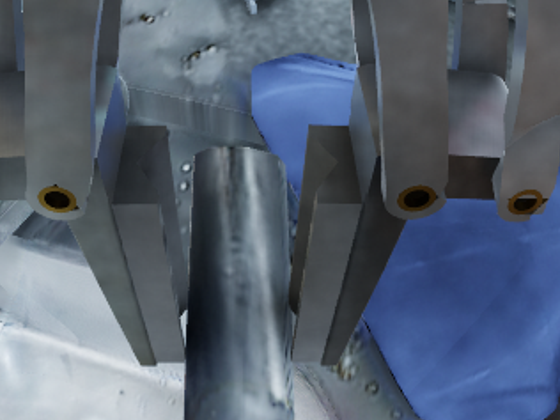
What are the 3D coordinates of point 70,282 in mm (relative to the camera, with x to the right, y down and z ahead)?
(-104, 35, 275)

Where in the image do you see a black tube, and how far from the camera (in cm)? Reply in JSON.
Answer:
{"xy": [222, 415], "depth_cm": 12.7}

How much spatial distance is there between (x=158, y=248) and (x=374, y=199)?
1.54 inches

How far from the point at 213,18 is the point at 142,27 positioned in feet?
0.118

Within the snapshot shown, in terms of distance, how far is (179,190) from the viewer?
26.3 centimetres

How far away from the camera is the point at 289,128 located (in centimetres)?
25.3

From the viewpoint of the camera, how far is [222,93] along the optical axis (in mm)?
263

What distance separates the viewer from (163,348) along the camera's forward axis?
5.24 inches

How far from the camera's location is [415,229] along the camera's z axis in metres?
0.236

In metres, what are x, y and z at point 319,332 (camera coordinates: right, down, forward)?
(0.009, 0.028, 0.130)

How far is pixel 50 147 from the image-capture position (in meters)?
0.074

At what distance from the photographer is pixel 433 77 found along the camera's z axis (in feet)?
0.224

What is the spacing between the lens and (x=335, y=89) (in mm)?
257
